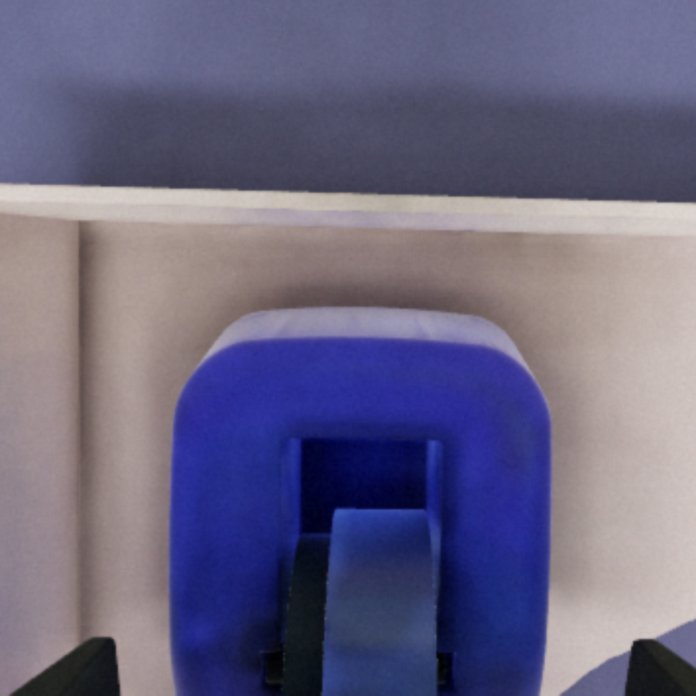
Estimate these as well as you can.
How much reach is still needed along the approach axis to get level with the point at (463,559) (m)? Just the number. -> 0.005
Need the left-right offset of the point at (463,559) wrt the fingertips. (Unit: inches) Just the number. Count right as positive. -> +0.5
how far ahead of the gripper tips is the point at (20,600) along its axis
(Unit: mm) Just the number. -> 26
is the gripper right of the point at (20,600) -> Yes
